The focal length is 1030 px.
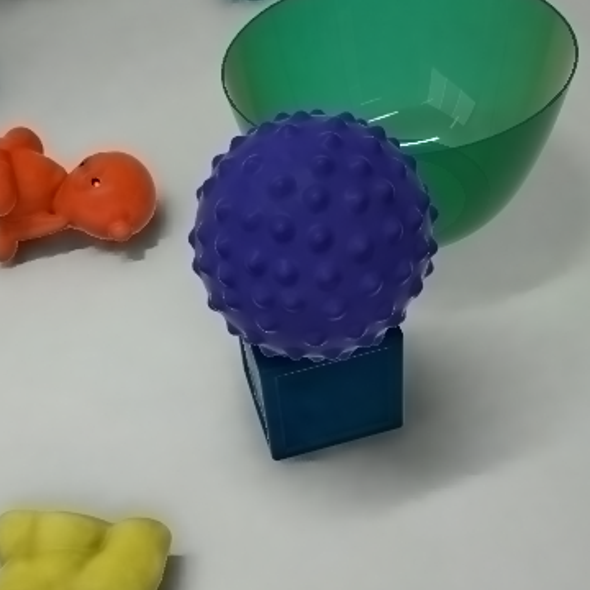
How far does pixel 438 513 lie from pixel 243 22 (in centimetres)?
38.7

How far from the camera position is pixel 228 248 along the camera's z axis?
32.8cm

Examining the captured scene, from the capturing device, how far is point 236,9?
67.7 centimetres

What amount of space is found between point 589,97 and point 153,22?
0.914 feet

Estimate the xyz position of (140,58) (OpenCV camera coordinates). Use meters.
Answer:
(-0.097, -0.146, 0.644)

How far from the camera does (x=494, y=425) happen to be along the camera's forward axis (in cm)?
41.2

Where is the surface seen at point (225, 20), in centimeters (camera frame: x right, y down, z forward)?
(-4.5, -17.3, 66.7)

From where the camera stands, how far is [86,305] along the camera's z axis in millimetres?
483

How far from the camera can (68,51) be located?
659 millimetres

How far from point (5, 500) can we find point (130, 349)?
0.092 meters

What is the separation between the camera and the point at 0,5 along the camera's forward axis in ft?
2.345

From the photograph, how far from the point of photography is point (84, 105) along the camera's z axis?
2.005 ft

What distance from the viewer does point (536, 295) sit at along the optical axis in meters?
0.463
